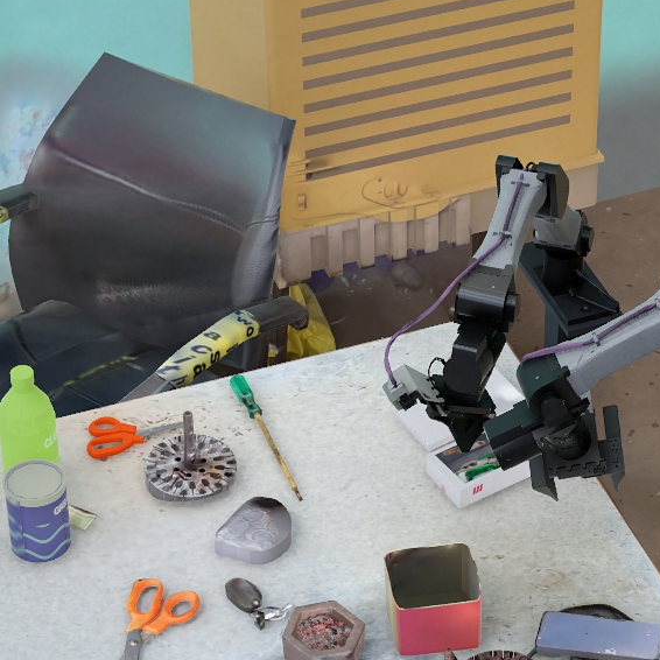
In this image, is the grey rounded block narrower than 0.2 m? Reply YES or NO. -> YES
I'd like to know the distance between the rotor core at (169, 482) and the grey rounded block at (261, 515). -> 0.15 m
